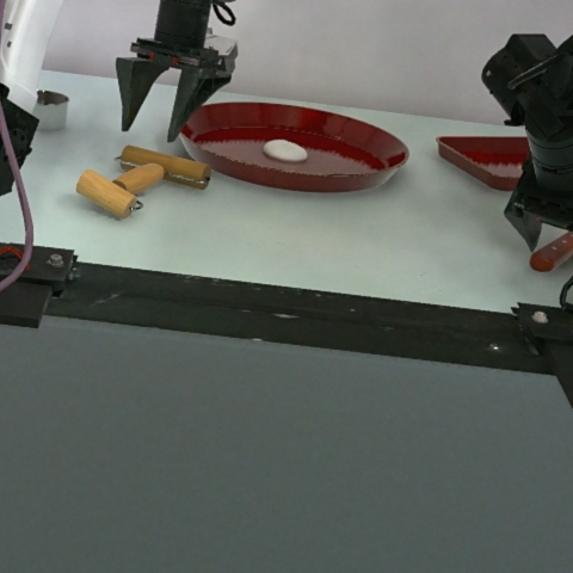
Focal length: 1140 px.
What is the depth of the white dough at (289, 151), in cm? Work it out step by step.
True size ≈ 5.8 cm
Edges: (263, 145), (306, 156)
Size in pixels = sqrt((306 - 263)^2 + (156 - 145)^2) = 44 px
Depth = focal length * true size / size in pixels = 1140 * 5.8 / 44 = 150.3 cm
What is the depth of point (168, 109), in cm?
162.1
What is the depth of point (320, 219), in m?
1.274
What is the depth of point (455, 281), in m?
1.152
